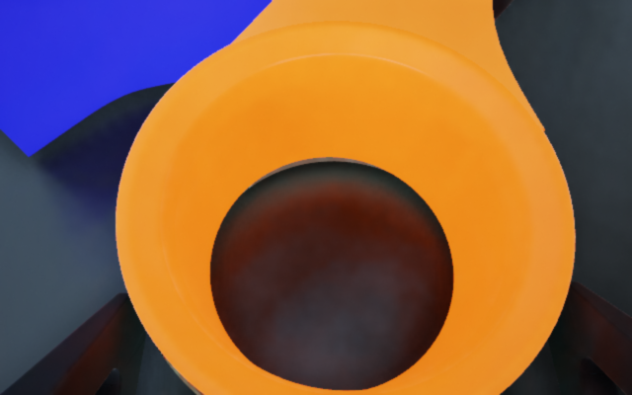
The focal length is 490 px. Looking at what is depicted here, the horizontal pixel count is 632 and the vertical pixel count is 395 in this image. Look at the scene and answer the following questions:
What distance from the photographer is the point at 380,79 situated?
11.0 centimetres

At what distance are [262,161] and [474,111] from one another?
5.7 cm

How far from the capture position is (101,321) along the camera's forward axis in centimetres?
9.1

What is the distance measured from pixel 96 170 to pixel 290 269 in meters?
0.07

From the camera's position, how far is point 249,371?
0.08 meters

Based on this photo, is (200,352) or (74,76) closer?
(200,352)

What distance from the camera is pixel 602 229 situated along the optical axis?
0.14 metres

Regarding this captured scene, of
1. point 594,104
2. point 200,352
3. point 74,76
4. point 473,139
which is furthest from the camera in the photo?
point 594,104

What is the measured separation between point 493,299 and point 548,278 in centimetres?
1.3

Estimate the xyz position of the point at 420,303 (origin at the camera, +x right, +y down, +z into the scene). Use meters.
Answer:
(0.028, 0.029, 0.132)

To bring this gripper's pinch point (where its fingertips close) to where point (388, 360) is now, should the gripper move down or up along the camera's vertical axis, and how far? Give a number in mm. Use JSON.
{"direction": "down", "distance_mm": 18}

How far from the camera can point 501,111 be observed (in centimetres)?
9.9

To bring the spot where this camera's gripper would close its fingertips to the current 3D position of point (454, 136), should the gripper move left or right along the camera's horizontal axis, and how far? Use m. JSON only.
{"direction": "right", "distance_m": 0.025}

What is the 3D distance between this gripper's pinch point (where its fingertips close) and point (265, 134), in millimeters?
47

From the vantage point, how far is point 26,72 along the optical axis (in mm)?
132

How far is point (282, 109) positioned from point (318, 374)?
0.217ft

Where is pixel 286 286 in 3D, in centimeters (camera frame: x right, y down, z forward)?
(-0.8, 2.4, 13.4)

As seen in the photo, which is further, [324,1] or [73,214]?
[73,214]

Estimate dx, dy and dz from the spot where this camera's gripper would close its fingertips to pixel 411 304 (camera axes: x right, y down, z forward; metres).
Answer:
(0.019, 0.005, 0.026)

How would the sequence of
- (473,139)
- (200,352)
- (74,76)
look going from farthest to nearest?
(74,76) > (473,139) > (200,352)

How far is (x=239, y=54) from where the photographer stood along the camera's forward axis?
101 millimetres

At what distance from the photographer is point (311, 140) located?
0.13 meters

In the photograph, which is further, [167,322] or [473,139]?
[473,139]

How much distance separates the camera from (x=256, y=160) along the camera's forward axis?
13.0 cm

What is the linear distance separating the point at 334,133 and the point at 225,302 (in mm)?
54

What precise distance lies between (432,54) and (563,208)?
1.60 inches

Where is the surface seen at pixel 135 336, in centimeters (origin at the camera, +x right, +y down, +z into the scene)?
(-3.8, 2.9, 10.4)
